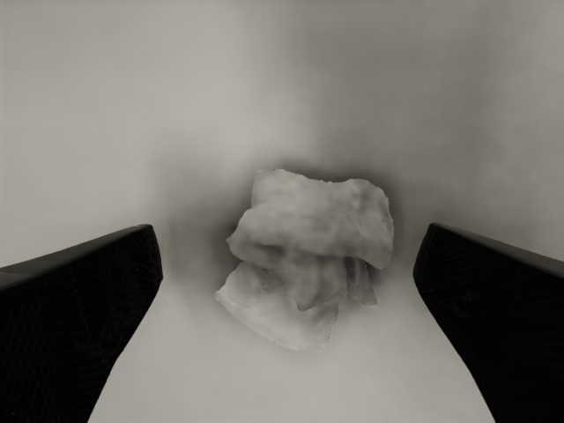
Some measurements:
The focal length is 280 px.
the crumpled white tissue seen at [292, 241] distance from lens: 9.3 cm
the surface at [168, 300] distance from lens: 11.8 cm
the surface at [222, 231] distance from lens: 10.6 cm
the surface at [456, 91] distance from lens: 9.0 cm
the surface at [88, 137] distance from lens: 9.4 cm
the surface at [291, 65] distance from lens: 8.7 cm
